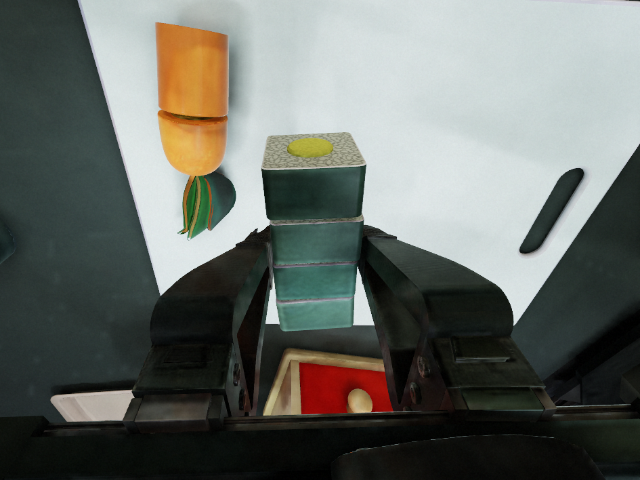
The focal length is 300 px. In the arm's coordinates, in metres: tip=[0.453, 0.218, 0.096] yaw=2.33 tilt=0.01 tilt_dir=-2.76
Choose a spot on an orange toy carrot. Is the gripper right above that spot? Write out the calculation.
Orange toy carrot: at (194, 158)
Spot straight below the gripper: (311, 214)
Error right in the image ≈ -0.066 m
Error up in the image ≈ 0.022 m
Image right, in the arm's axes = (cos(yaw), sin(yaw)) = (cos(2.33), sin(2.33)) = (-0.688, 0.725)
Image up, in the arm's axes = (-sin(yaw), cos(yaw)) = (-0.725, -0.688)
Move = error right * image right + error up * image up = -0.066 * (-0.688, 0.725) + 0.022 * (-0.725, -0.688) = (0.029, -0.063) m
Goal = tip + move = (0.453, 0.218) + (0.029, -0.063) = (0.482, 0.155) m
Distance to move = sqrt(0.029^2 + (-0.063)^2) = 0.069 m
Lined up (within 0.02 m)? 0.069 >= 0.02, so no
